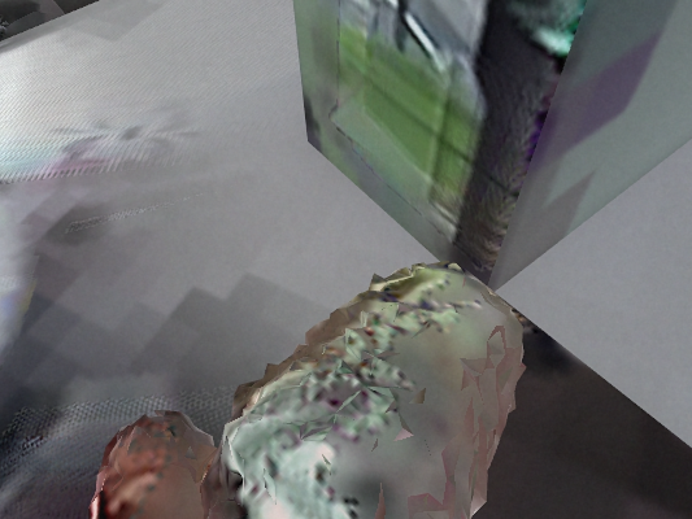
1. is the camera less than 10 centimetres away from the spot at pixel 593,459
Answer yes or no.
no
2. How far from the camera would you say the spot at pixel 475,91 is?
21.2 centimetres
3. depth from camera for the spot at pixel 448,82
22.2 centimetres
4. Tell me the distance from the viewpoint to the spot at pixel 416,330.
17.6 centimetres
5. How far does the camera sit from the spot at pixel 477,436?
16.7 centimetres
